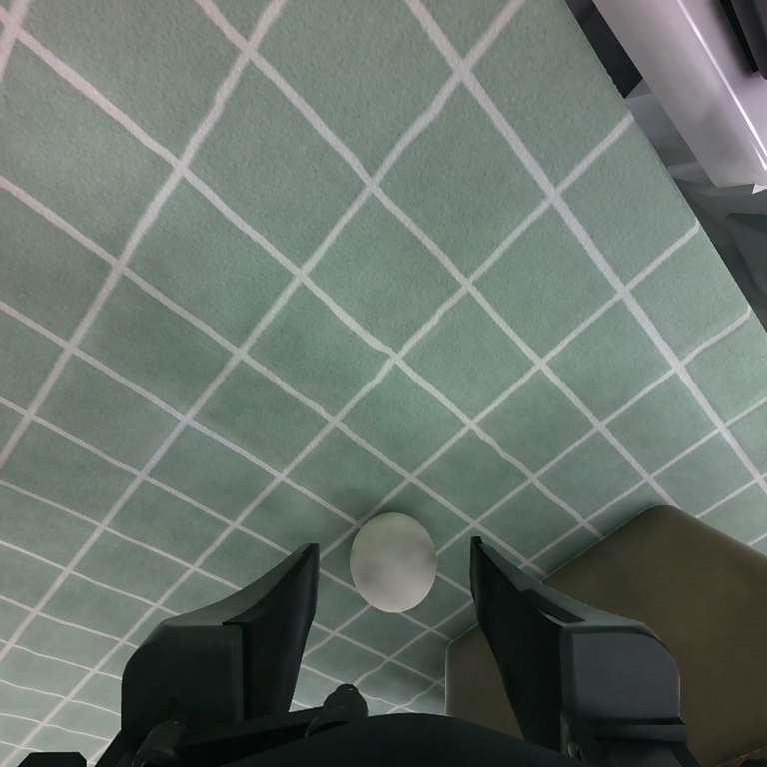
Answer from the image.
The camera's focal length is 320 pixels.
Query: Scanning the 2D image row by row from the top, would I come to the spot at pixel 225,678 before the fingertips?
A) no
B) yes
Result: A
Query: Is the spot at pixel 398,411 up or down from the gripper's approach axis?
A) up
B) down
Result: A
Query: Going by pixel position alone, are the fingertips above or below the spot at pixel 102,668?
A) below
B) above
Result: B
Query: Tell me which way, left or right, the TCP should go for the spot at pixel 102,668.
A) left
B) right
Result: A
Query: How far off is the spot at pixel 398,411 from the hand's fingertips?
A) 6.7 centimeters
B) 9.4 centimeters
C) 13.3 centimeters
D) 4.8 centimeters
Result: A
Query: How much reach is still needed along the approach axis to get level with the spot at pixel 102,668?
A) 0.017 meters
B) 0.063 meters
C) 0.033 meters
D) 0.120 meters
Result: B
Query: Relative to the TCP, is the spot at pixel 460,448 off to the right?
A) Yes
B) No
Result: A
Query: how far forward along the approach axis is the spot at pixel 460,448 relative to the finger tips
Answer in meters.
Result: 0.020 meters
